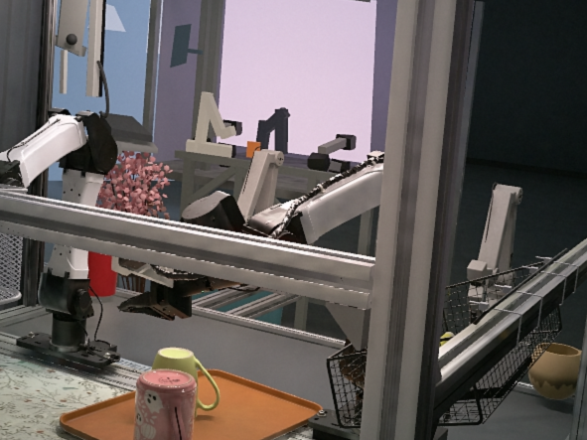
the black wire basket at 533,269 camera distance (centimetres) ... 112
point 345,319 camera distance (centimetres) ... 67
point 576,408 camera distance (centimetres) ... 163
point 279,156 camera distance (centimetres) ... 246
point 500,220 camera distance (centimetres) ... 212
point 14,412 camera distance (centimetres) ... 156
estimated depth of point 346,321 (centimetres) ... 67
point 200,232 depth (centimetres) ... 72
